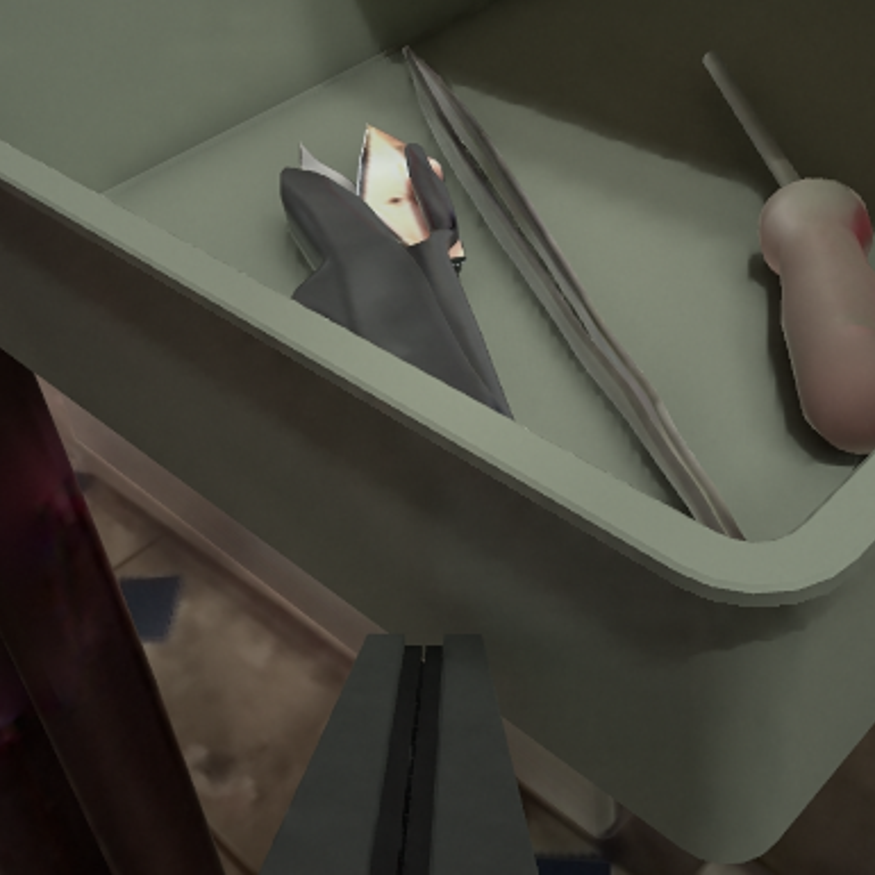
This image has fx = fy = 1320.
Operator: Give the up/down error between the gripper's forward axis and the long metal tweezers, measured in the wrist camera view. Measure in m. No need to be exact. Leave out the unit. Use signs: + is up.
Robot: 0.03
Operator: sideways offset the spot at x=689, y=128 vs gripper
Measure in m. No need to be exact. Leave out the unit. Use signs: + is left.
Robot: -0.05
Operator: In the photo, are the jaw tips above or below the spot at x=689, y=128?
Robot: below
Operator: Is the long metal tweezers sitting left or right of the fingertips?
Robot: right
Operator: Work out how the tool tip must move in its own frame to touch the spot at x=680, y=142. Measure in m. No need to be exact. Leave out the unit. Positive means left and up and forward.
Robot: [-0.05, 0.08, 0.13]
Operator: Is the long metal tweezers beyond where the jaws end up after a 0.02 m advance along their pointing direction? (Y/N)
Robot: Y
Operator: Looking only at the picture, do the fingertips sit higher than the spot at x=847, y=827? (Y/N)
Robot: Y
